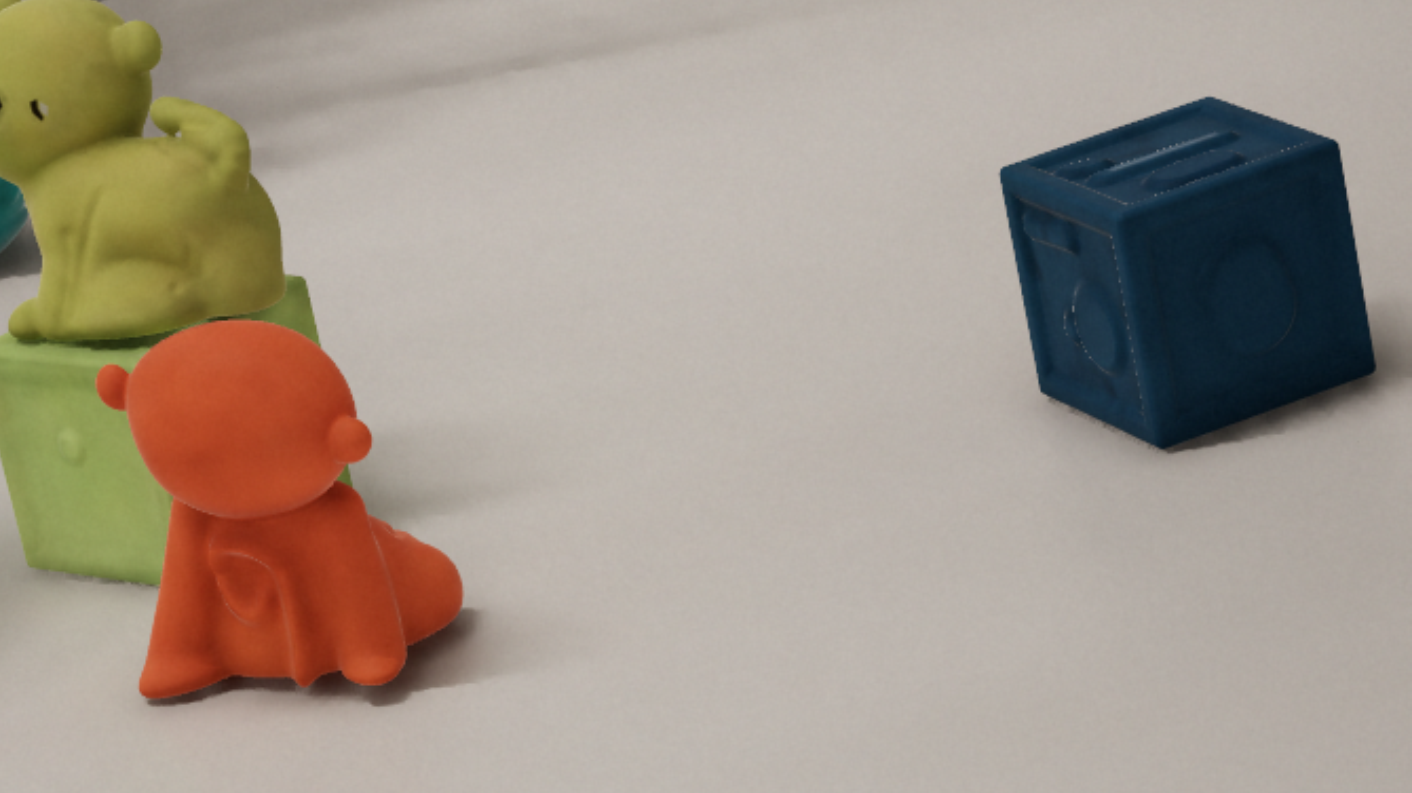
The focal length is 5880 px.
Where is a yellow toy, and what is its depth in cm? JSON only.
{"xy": [199, 216], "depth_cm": 127.8}
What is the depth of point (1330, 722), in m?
1.092
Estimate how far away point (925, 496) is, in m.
1.246
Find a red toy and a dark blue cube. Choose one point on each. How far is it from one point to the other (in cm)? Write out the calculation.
Red toy: pixel (245, 524), depth: about 121.0 cm
Dark blue cube: pixel (1237, 273), depth: about 123.5 cm
Gap in the image plane: about 21.5 cm
Depth gap = 123.5 - 121.0 = 2.5 cm
Total distance = sqrt(gap in the image plane^2 + depth gap^2) = sqrt(21.5^2 + 2.5^2) = 21.6 cm
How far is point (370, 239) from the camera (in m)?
1.502
